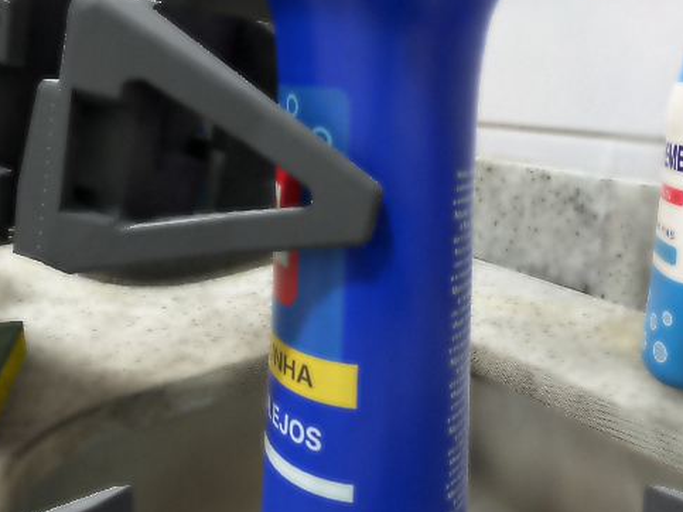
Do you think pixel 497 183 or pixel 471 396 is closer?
pixel 471 396

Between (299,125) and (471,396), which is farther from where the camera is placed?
(471,396)

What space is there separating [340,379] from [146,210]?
0.066m

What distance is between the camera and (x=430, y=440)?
171 mm

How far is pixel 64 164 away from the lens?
0.149m

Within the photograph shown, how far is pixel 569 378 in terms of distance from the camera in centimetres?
38.2

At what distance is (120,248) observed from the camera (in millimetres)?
156

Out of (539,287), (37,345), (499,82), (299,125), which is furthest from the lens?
(499,82)

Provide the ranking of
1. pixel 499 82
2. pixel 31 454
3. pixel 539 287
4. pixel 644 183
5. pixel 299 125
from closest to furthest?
pixel 299 125 → pixel 31 454 → pixel 644 183 → pixel 539 287 → pixel 499 82

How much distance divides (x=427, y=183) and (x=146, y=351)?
1.032 feet

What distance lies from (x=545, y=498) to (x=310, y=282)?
1.036 ft

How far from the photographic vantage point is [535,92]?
54.5 centimetres

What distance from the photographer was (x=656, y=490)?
11.0cm

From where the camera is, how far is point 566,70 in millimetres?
516

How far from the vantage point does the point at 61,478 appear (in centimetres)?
34.1

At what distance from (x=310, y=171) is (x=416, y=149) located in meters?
0.025

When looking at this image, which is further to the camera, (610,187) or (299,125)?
(610,187)

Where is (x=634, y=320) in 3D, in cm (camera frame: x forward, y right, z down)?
(46.8, 21.3, 4.6)

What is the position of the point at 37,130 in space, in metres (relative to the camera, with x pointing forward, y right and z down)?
(0.150, -0.071, -0.029)

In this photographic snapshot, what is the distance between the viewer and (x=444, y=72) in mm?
147

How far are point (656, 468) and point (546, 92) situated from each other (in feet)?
1.040

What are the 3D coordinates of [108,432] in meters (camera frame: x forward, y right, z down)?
(0.360, -0.128, 0.096)

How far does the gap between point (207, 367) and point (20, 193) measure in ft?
0.839
